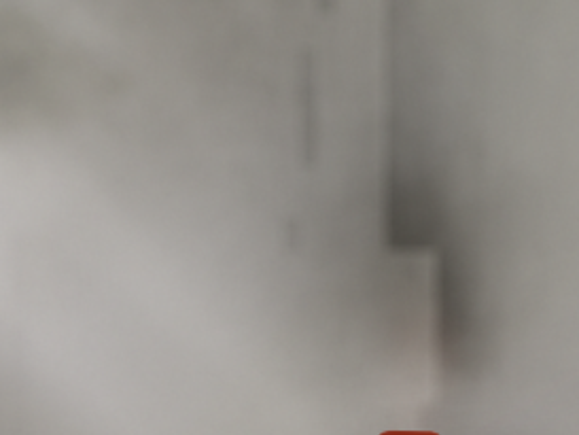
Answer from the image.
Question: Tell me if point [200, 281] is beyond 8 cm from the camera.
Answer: yes

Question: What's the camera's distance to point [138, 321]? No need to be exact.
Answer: 17 cm

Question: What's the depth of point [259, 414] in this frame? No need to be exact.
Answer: 18 cm

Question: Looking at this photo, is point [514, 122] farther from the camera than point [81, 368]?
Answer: no

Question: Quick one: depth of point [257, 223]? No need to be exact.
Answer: 16 cm

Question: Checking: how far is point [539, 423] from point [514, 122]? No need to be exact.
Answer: 4 cm

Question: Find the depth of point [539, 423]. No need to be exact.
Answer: 17 cm

